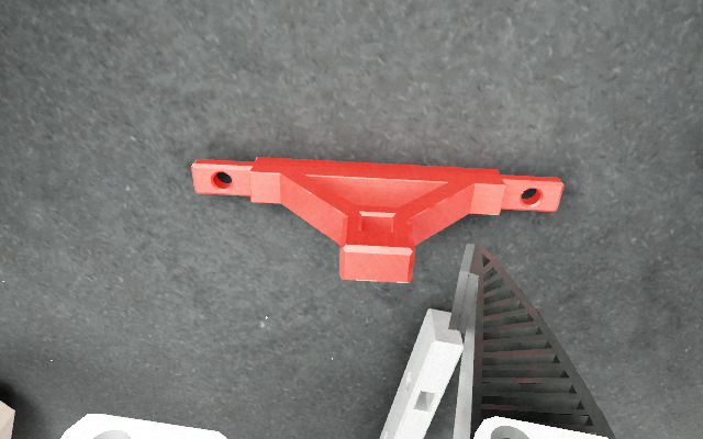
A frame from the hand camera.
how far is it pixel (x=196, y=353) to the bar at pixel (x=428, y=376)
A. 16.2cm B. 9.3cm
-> B. 9.3cm
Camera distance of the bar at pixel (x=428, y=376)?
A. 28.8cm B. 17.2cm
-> B. 17.2cm
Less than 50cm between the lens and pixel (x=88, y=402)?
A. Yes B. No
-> A. Yes
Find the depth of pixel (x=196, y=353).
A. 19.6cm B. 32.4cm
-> A. 19.6cm
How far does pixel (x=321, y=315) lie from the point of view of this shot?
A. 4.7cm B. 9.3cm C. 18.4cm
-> C. 18.4cm
